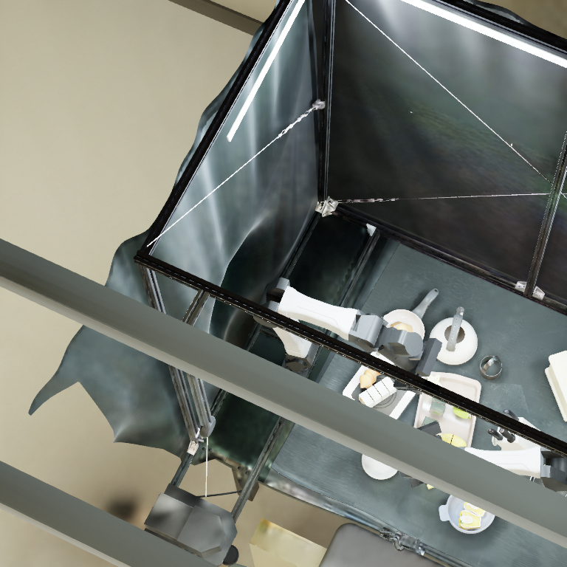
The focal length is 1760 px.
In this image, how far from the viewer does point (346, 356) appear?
10.660 ft

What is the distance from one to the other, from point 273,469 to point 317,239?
64.8 cm

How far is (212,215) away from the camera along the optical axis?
148.66 inches

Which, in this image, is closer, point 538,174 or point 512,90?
point 512,90

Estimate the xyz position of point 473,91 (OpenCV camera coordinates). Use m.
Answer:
(0.413, -0.417, 3.828)

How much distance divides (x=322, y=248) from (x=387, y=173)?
384 mm

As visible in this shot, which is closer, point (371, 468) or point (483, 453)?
point (483, 453)

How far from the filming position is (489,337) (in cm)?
460.3

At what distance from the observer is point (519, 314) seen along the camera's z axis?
462.4 cm

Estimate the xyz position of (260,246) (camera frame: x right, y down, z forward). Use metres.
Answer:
(-0.056, -0.092, 4.417)

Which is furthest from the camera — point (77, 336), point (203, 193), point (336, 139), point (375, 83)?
point (336, 139)

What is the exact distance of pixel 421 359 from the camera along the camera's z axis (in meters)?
4.16

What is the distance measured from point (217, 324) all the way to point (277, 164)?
0.53 metres

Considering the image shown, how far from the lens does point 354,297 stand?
4.66 meters

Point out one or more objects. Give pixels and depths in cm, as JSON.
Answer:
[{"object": "white kettle", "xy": [455, 328], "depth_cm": 448.6}]

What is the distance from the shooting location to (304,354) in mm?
4417

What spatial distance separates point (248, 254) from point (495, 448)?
0.80 m

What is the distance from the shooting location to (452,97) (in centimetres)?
389.3
